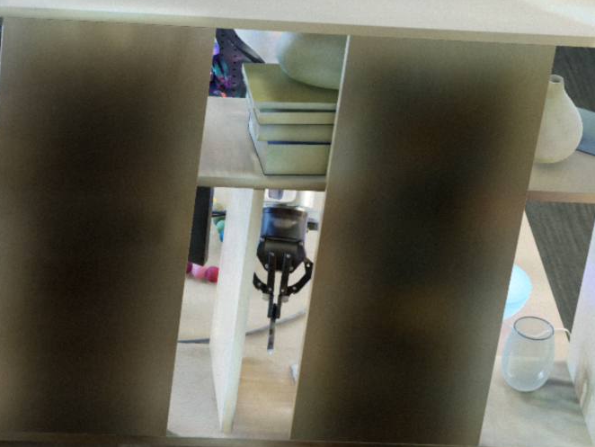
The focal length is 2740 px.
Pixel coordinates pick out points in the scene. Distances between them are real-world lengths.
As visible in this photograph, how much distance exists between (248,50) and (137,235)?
1.257 m

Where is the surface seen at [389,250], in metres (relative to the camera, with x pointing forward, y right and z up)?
(4.070, 0.137, -0.040)

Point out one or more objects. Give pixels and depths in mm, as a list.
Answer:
- glass container [520,354]: 4375 mm

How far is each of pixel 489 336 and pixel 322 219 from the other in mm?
347

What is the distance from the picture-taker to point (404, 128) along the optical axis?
395.5 centimetres

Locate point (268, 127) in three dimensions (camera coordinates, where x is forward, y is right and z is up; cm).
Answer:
(395.9, -4.2, 13.9)

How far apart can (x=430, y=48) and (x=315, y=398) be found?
24.81 inches

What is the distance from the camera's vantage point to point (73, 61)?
383.3 cm

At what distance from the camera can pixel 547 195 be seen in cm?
406.0

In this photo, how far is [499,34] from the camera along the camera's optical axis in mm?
3885

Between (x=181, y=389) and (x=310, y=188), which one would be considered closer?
(x=310, y=188)

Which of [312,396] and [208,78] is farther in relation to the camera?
[312,396]

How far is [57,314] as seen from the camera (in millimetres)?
4068

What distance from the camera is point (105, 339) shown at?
4.103 meters

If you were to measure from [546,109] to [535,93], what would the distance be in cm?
12.7

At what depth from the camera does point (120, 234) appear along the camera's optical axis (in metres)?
4.002

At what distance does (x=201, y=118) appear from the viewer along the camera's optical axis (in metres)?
3.907
